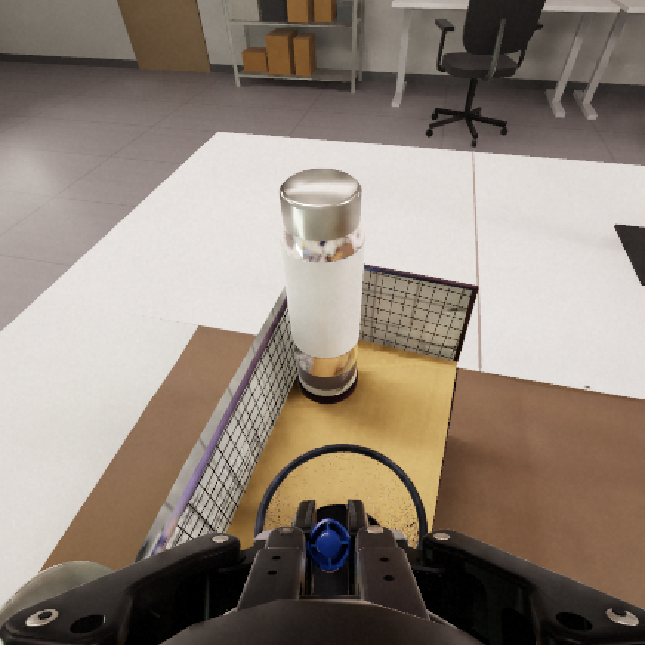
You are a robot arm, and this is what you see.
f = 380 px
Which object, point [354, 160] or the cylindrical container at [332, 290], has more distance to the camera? Point [354, 160]
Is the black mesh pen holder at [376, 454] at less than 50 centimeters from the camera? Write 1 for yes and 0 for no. 1
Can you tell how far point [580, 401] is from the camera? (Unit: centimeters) 53.1 centimeters
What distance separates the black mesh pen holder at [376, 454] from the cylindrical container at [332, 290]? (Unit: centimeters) 11.0 centimeters
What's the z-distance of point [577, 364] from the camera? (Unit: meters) 0.578 meters
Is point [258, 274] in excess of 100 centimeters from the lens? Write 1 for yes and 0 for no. 0
